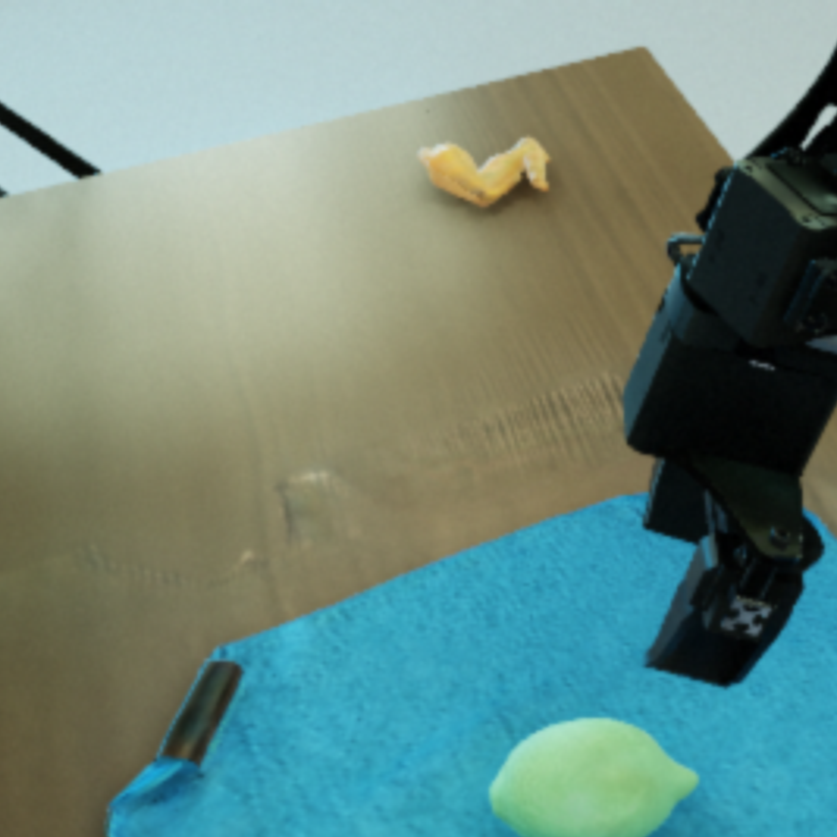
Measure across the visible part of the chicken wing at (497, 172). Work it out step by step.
True span ≈ 6.2 cm
Endpoints: (429, 178), (545, 169)
Apparent span = √((545 − 429)² + (178 − 169)²) = 116 px
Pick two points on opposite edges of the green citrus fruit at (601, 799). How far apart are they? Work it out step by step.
True span ≈ 4.8 cm
Endpoints: (527, 739), (647, 836)
Apparent span = √((647 − 527)² + (836 − 739)²) = 154 px
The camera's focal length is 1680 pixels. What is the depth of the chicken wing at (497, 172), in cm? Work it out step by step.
Distance = focal length × true span ÷ apparent span = 1680 × 6.2 ÷ 116 = 89.8 cm
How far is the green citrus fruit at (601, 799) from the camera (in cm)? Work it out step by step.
Distance = focal length × true span ÷ apparent span = 1680 × 4.8 ÷ 154 = 52.4 cm
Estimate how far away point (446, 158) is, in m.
0.89
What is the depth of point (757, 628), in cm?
43.0
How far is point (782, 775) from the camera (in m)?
0.56
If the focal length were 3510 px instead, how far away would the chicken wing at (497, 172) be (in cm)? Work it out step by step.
Distance = focal length × true span ÷ apparent span = 3510 × 6.2 ÷ 116 = 187.6 cm
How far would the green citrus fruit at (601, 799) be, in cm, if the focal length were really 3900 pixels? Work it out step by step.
Distance = focal length × true span ÷ apparent span = 3900 × 4.8 ÷ 154 = 121.6 cm
